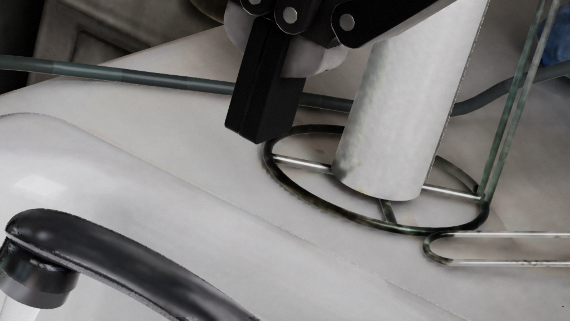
the faucet spout at (x=153, y=279) compared to the wire paper towel holder at (x=481, y=188), nearer ... the faucet spout
closer: the grey cord at (x=217, y=88) or the surface at (x=310, y=269) ... the surface at (x=310, y=269)
straight-line distance the wire paper towel holder at (x=481, y=188) to the grey cord at (x=217, y=88) ... 160 millimeters
the surface at (x=98, y=77) camera depth ... 1221 millimeters
the sieve at (x=520, y=233) distance from lens ... 1141 millimeters
